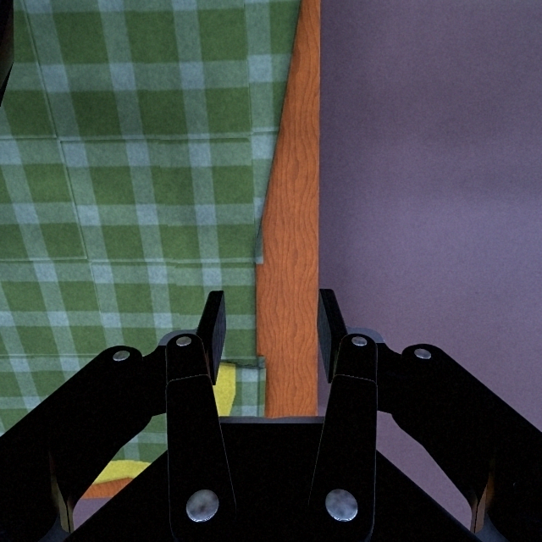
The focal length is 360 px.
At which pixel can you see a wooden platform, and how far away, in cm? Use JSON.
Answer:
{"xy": [286, 193], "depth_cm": 25.3}

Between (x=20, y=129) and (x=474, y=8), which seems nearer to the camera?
(x=20, y=129)

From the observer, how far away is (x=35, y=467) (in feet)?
0.25

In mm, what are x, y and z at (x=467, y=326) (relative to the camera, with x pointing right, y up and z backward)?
(227, -64, -419)

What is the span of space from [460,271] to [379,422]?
22.5 cm

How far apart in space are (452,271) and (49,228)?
379mm

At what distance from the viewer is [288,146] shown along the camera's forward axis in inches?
9.46

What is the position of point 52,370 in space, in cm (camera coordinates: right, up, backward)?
(-18.3, -8.3, -30.3)

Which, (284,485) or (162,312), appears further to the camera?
(162,312)

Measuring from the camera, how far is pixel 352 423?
0.08m

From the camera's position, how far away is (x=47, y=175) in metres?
0.24

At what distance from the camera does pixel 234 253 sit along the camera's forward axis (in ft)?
0.87

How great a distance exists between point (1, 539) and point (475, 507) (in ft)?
0.34

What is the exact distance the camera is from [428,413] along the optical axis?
0.12 meters

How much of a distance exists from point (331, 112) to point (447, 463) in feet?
0.98

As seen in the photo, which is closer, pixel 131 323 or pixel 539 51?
pixel 131 323

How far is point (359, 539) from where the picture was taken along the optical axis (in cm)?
6.1

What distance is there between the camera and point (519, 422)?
0.09 meters
